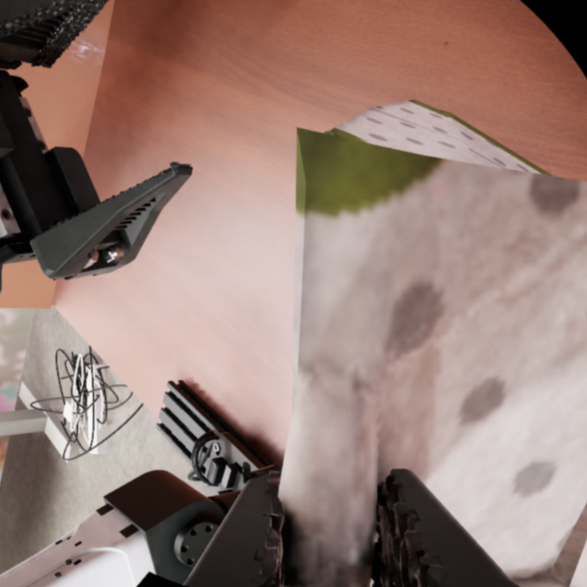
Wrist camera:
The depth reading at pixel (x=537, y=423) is 12.7 centimetres.
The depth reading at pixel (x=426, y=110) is 40.7 centimetres.
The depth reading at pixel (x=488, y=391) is 11.9 centimetres.
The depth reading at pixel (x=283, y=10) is 68.8 centimetres.
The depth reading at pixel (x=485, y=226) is 10.5 centimetres.
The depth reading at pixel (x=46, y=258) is 33.7 centimetres.
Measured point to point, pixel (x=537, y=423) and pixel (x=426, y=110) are 30.8 centimetres apart.
